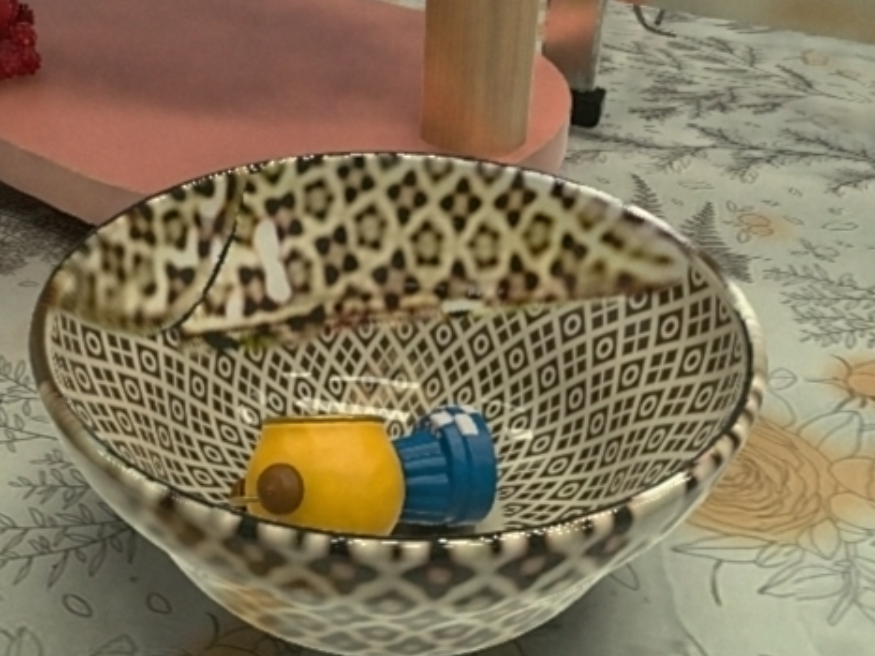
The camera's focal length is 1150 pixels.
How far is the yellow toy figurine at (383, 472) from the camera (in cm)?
21.4
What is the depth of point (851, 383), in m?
0.279
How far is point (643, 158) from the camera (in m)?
0.394
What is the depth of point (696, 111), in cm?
43.0
